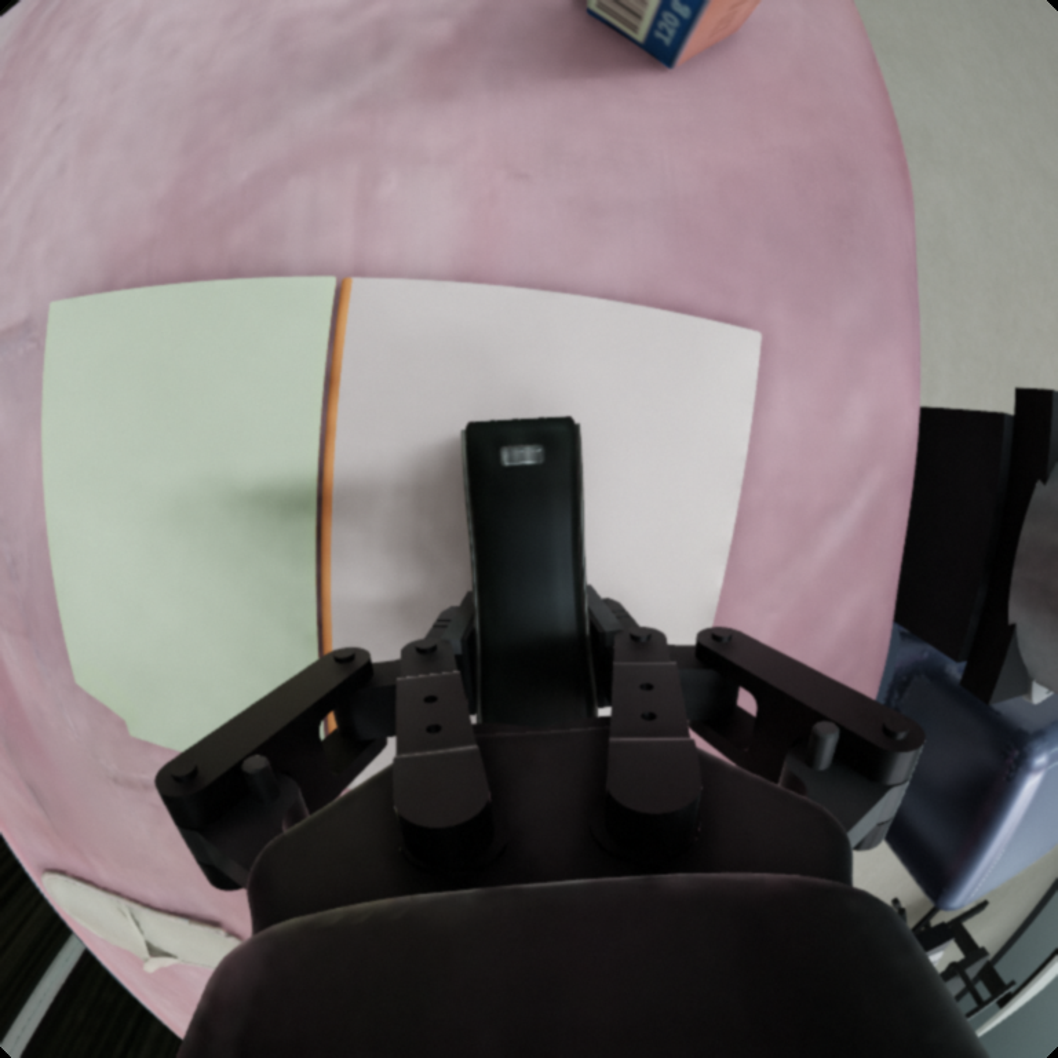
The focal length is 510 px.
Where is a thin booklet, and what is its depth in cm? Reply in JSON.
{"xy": [193, 577], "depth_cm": 17.5}
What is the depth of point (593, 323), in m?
0.162
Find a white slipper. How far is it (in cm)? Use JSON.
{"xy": [117, 927], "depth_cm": 24.6}
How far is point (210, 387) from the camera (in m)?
0.159
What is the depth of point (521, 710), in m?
0.121
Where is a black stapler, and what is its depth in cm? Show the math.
Location: (550, 668)
Endpoints: (471, 575), (585, 569)
Span in pixels = √((585 - 471)² + (575 - 569)²) = 114 px
Real span ≈ 2.7 cm
Depth = focal length · real span / span in pixels = 510 · 2.7 / 114 = 12.1 cm
